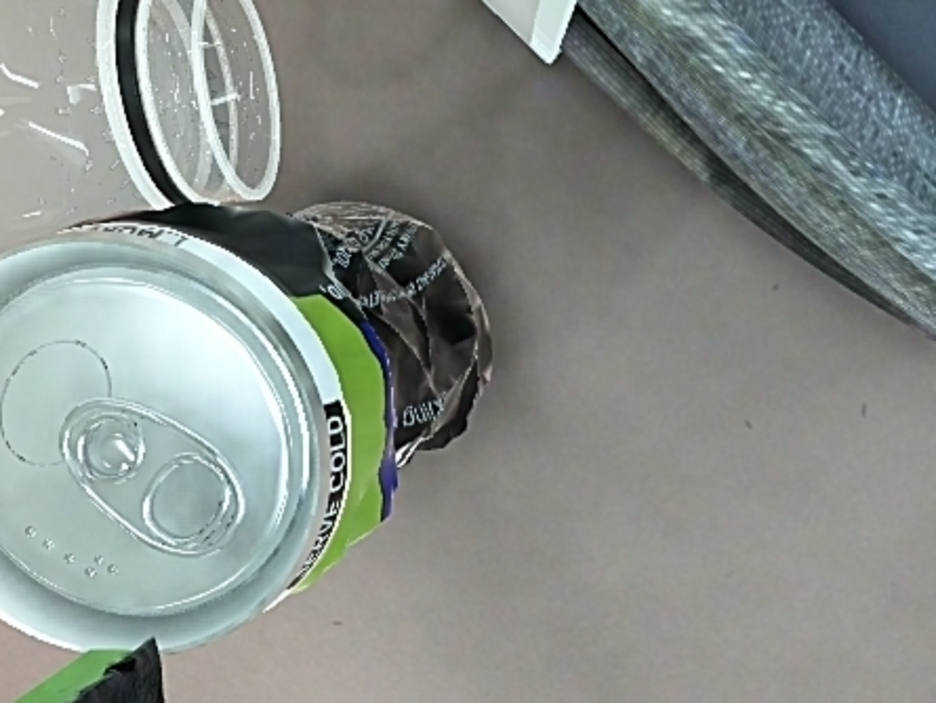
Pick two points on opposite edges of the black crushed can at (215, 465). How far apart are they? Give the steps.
Real size: about 5.5 cm
Edges: (127, 210), (265, 610)
Size in pixels = sqrt((265 - 127)^2 + (610 - 210)^2) = 423 px
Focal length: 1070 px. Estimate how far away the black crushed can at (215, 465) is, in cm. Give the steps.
Depth = focal length * real size / size in pixels = 1070 * 5.5 / 423 = 13.9 cm
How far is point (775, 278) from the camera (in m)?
0.250
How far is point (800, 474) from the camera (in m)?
0.267
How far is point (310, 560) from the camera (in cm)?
14.3
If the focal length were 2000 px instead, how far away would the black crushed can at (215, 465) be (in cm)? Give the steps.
Depth = focal length * real size / size in pixels = 2000 * 5.5 / 423 = 26.0 cm
